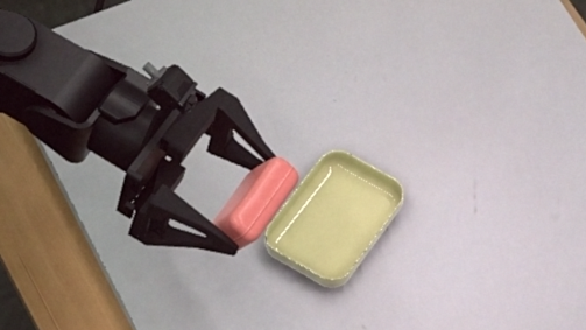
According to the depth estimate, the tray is 6.1 ft from the camera.
